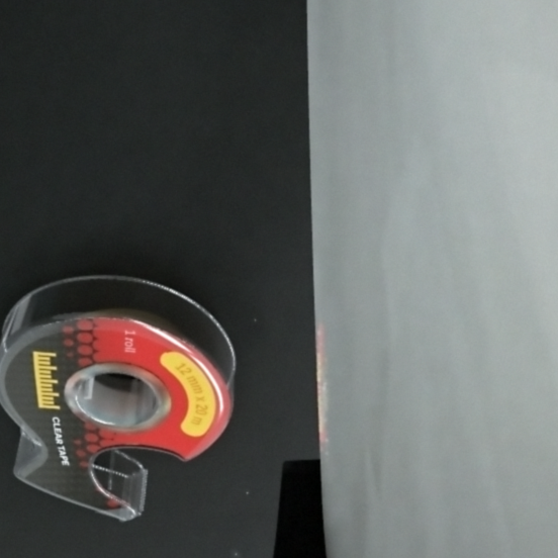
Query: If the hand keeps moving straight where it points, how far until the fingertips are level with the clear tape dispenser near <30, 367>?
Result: ~12.0cm
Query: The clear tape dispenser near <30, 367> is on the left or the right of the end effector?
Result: left
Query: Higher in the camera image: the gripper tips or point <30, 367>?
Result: point <30, 367>
